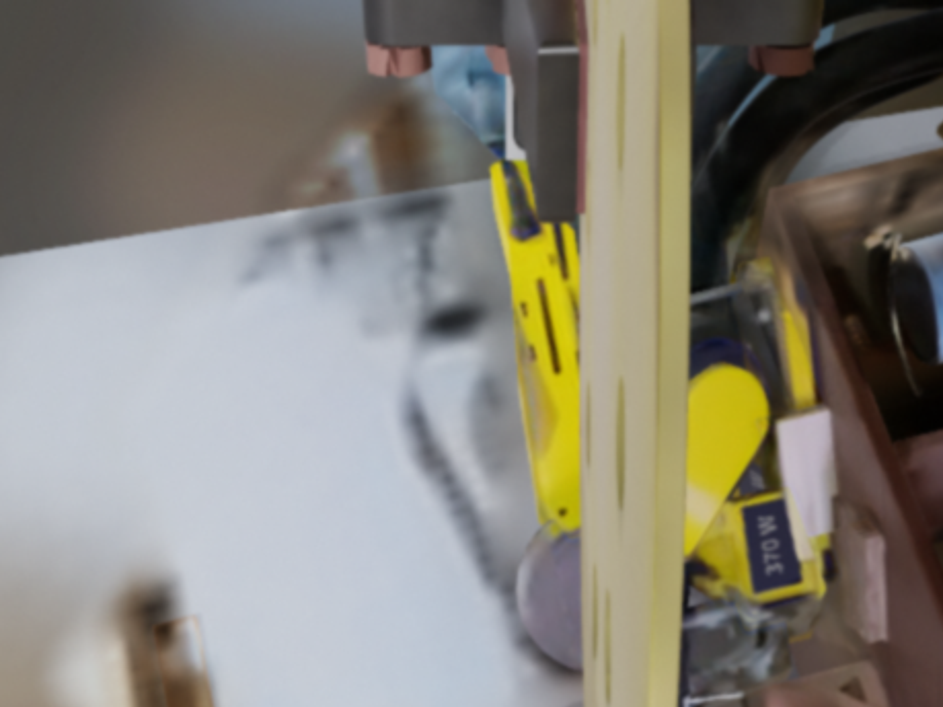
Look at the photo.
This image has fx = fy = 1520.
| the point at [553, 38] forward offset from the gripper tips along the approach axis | 8.9 cm |
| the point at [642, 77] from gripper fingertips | 3.6 cm |
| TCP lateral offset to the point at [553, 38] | left: 0.5 cm |
